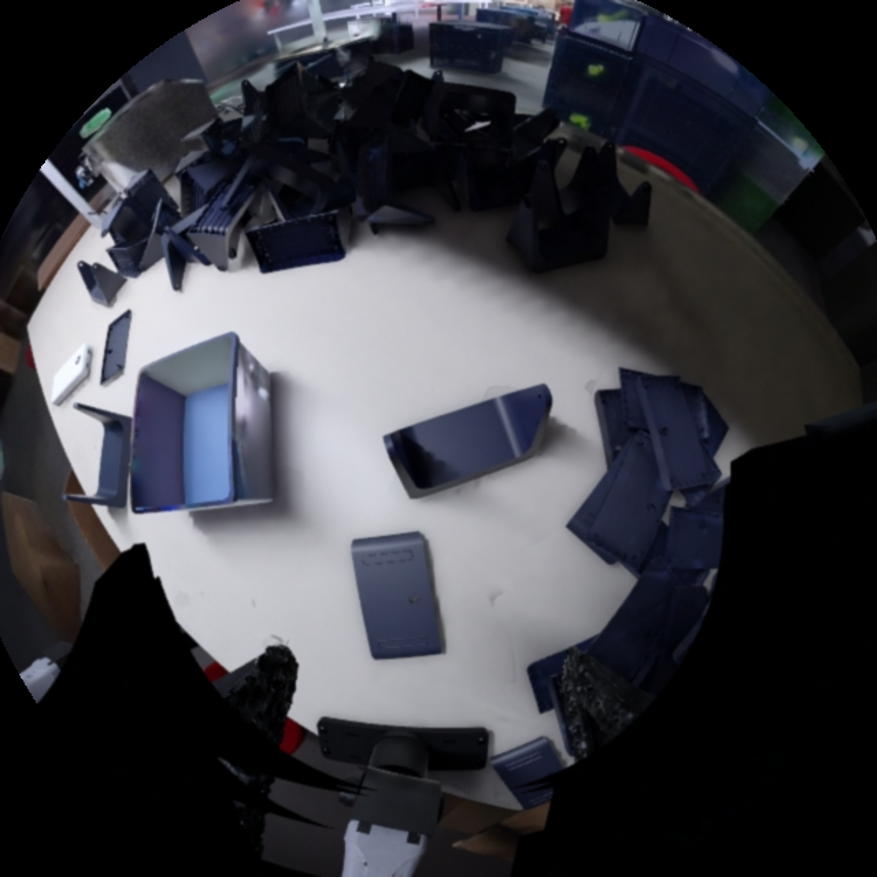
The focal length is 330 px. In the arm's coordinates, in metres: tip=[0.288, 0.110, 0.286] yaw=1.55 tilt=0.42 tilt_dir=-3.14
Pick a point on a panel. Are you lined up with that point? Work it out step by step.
Panel: at (380, 569)
Going straight down, the gripper lands at: (436, 560)
Offset right in the picture ≈ -0.057 m
Offset up in the picture ≈ -0.009 m
Picture right, in the arm's axes = (cos(yaw), sin(yaw)) = (cos(1.55), sin(1.55)) = (0.021, 1.000)
Picture up, in the arm's axes = (-sin(yaw), cos(yaw)) = (-1.000, 0.021)
Move = offset right · picture right + offset up · picture up = -0.057 · (0.021, 1.000) + (-0.009) · (-1.000, 0.021) = (0.008, -0.057) m
Goal = tip + move = (0.288, 0.110) + (0.008, -0.057) = (0.296, 0.053) m
Distance to move = √(0.008² + (-0.057)²) = 0.058 m
Lined up (within 0.02 m)? 0.058 ≥ 0.02, so no
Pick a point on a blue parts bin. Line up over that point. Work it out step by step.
Blue parts bin: at (214, 395)
Going straight down, the gripper lands at: (436, 560)
Offset right in the picture ≈ -0.288 m
Offset up in the picture ≈ 0.183 m
Picture right, in the arm's axes = (cos(yaw), sin(yaw)) = (cos(1.55), sin(1.55)) = (0.021, 1.000)
Picture up, in the arm's axes = (-sin(yaw), cos(yaw)) = (-1.000, 0.021)
Move = offset right · picture right + offset up · picture up = -0.288 · (0.021, 1.000) + 0.183 · (-1.000, 0.021) = (-0.189, -0.284) m
Goal = tip + move = (0.288, 0.110) + (-0.189, -0.284) = (0.099, -0.174) m
Distance to move = √((-0.189)² + (-0.284)²) = 0.341 m
Lined up already (within 0.02 m)? 0.341 ≥ 0.02, so no
